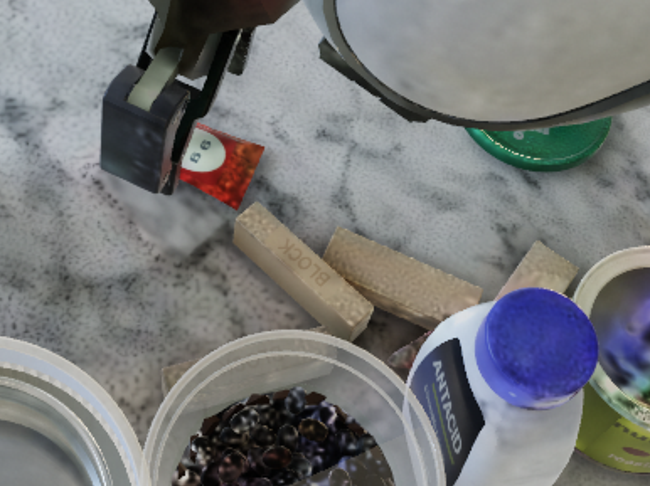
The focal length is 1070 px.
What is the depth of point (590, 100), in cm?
22.8
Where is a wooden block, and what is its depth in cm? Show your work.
Position in the image: (268, 248)
Opposite edges: (239, 217), (363, 329)
Size in the image = sqrt((363 - 239)^2 + (329 - 217)^2) = 167 px
Real size ≈ 7.7 cm
Distance from the camera = focal length * real size / size in the image = 1070 * 7.7 / 167 = 49.3 cm
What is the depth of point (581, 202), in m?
0.56
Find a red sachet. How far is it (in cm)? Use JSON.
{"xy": [226, 158], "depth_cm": 53.6}
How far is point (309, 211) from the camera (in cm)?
53.3
